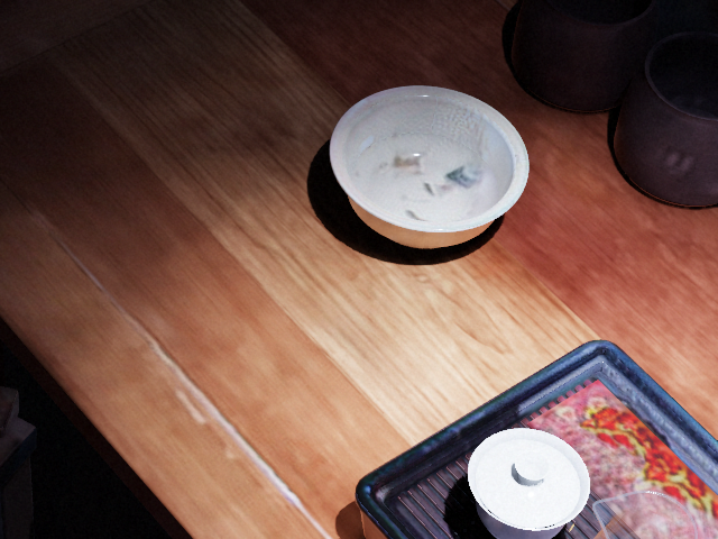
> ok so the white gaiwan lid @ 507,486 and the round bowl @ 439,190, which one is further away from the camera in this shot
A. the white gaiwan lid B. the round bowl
B
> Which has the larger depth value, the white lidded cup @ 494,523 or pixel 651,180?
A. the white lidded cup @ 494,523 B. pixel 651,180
B
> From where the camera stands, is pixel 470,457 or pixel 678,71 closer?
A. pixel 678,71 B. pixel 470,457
B
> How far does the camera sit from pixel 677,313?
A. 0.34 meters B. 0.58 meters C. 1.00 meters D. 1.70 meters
D
